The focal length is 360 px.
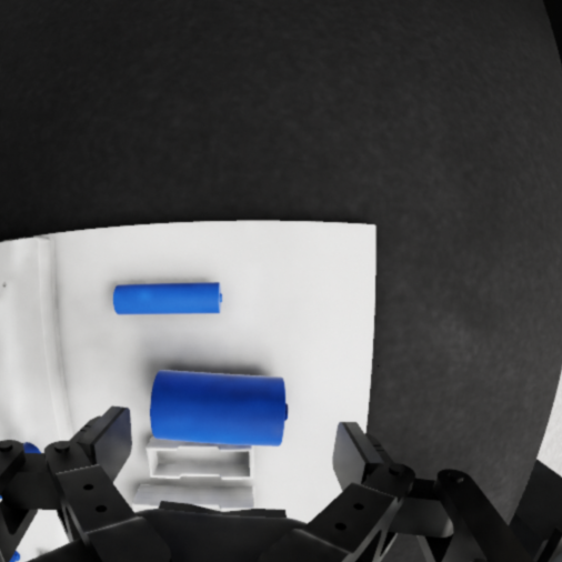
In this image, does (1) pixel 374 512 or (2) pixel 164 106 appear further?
(2) pixel 164 106

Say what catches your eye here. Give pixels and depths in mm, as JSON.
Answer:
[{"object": "thick blue cylinder", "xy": [174, 418], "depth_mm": 137}, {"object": "thin blue cylinder", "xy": [161, 293], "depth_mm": 153}]

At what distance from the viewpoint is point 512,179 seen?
191mm

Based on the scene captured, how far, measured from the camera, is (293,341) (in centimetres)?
17.4

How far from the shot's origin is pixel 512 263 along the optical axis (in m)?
0.192

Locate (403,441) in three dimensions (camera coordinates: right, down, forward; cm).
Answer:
(7.4, 9.3, 18.9)

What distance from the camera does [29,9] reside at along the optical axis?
0.517 ft

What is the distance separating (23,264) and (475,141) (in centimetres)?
26.0

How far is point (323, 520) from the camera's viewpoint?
0.062 meters

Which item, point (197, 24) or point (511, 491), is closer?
point (197, 24)

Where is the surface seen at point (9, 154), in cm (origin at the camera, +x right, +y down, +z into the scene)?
(-15.7, -8.2, 16.2)

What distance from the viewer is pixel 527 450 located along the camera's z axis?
200mm

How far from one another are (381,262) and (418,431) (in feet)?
0.336

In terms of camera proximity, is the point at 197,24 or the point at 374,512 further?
the point at 197,24

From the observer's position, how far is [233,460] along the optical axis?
0.172 meters

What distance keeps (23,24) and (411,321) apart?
1.044 feet

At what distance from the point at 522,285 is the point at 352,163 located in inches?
5.18

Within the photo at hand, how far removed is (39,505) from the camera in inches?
2.92
